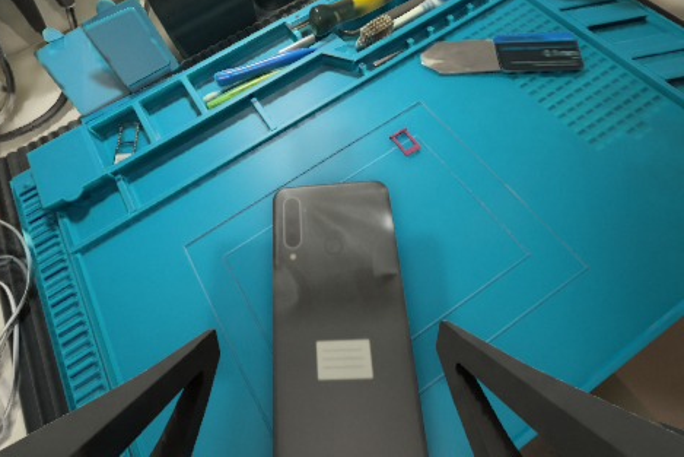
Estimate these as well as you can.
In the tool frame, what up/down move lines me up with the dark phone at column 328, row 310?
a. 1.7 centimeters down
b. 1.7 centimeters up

a

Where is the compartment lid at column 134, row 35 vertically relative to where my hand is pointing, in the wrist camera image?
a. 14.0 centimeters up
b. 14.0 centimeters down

a

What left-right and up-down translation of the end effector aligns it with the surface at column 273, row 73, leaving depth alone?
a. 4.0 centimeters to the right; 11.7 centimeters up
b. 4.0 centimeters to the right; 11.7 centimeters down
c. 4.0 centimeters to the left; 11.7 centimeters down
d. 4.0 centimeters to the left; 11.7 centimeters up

d

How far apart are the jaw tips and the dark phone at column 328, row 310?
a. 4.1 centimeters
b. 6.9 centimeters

a

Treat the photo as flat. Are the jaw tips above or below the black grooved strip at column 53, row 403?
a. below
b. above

b

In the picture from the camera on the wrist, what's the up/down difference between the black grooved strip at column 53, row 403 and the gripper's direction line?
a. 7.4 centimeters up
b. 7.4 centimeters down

b

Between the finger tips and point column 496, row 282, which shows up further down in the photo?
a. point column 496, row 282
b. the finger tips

b

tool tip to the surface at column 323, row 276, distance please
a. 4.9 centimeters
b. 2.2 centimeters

a

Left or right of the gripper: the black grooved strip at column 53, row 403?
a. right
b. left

b

